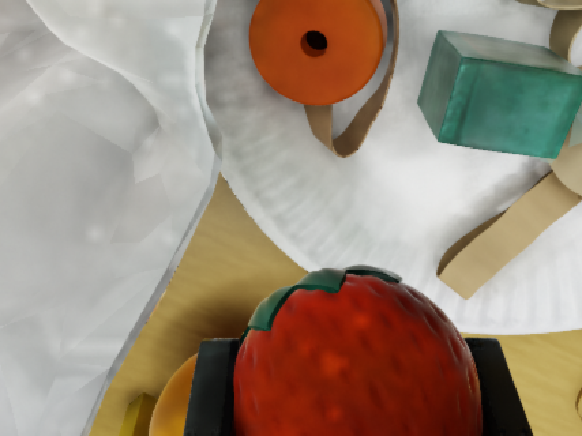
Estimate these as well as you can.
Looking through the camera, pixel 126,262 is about 3.5 inches away.
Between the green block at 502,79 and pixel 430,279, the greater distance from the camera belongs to pixel 430,279.
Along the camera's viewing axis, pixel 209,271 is 8.6 inches out.
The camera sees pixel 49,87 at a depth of 3.9 inches.
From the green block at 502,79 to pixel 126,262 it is 4.1 inches.
